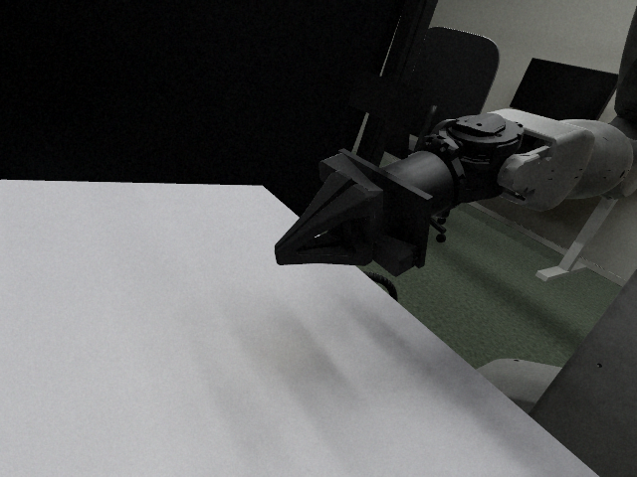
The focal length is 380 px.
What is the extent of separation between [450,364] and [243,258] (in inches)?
10.09

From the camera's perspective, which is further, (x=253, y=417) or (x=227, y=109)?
(x=227, y=109)

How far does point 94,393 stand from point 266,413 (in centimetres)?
11.7

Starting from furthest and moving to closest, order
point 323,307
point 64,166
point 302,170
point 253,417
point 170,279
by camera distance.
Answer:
point 302,170 > point 64,166 > point 323,307 > point 170,279 > point 253,417

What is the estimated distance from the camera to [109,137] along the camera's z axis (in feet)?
3.958

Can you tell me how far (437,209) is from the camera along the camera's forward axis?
314mm

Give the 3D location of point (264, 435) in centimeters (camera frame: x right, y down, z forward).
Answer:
(-3.7, 13.6, 26.1)

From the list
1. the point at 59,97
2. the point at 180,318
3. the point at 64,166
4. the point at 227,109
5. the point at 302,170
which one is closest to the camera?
the point at 180,318

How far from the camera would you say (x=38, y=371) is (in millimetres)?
258

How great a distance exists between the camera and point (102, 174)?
1258 mm

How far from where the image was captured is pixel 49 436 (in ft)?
0.733

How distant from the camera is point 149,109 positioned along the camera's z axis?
1.243m

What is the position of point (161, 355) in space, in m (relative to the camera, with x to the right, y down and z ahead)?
(-0.123, 0.092, 0.297)

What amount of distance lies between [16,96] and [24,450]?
116.3 cm

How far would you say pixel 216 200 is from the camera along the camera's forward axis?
1.908 ft

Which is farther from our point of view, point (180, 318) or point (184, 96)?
point (184, 96)

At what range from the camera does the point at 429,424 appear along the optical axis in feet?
1.013

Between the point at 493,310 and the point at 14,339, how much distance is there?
185.3 centimetres

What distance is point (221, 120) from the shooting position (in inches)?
53.59

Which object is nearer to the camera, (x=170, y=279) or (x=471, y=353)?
(x=170, y=279)

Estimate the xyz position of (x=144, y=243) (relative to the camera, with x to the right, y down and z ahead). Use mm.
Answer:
(-195, 6, 426)

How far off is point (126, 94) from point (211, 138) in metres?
0.302

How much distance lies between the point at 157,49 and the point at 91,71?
0.672 feet
